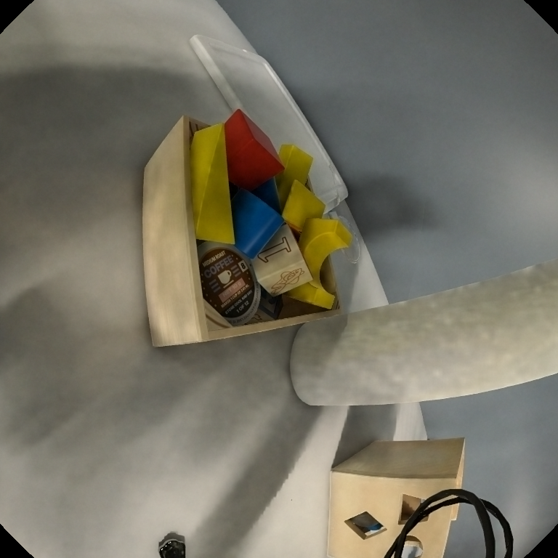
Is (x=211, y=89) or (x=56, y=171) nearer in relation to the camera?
(x=56, y=171)

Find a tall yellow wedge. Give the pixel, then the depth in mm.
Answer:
(210,172), 111 mm

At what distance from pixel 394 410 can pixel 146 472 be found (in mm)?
443

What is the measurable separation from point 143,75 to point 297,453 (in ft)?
1.319

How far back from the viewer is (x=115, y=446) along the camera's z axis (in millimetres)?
103

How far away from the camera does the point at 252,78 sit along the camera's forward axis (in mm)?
313

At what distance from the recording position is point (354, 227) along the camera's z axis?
1.504 ft

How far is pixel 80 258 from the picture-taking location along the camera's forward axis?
0.388ft

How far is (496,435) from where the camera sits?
453mm

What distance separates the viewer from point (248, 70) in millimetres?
311

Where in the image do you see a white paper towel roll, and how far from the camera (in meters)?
[507, 332], 0.114 meters

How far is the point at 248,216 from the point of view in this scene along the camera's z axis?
137 millimetres

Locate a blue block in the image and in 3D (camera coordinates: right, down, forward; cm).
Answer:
[244,208], at (-1.9, -3.9, 13.9)

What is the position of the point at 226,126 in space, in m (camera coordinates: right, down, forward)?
(-0.032, -0.094, 0.136)

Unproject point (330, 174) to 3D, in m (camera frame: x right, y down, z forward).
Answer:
(0.087, -0.177, 0.405)

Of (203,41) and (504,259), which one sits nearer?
(203,41)

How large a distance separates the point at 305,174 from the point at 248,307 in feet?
0.404

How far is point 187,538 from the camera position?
10.3 cm

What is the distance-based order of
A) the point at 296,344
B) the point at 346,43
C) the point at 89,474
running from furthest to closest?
the point at 346,43, the point at 296,344, the point at 89,474

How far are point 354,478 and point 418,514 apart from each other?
118 millimetres
